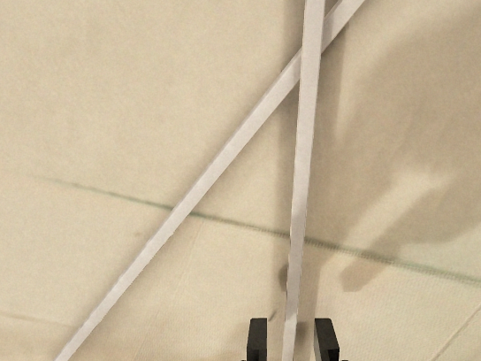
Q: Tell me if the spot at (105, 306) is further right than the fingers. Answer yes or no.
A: No
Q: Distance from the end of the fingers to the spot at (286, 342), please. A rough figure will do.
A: 1cm
